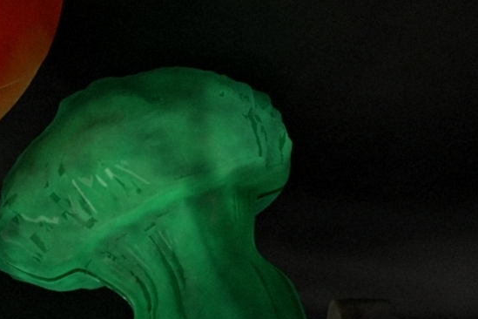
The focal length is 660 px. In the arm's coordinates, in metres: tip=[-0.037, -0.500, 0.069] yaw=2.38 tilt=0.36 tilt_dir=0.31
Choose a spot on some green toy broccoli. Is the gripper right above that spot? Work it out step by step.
Green toy broccoli: at (191, 150)
Going straight down, the gripper lands at: (91, 202)
Offset right in the picture ~ 0.014 m
Offset up in the picture ~ 0.003 m
Picture right, in the arm's axes = (cos(yaw), sin(yaw)) = (cos(2.38), sin(2.38)) = (-0.724, 0.690)
Picture up, in the arm's axes = (-sin(yaw), cos(yaw)) = (-0.690, -0.724)
Move = offset right * picture right + offset up * picture up = 0.014 * (-0.724, 0.690) + 0.003 * (-0.690, -0.724) = (-0.012, 0.007) m
Goal = tip + move = (-0.037, -0.500) + (-0.012, 0.007) = (-0.049, -0.493) m
Distance to move = sqrt((-0.012)**2 + 0.007**2) = 0.014 m
Lined up (within 0.02 m)? 0.014 < 0.02, so yes
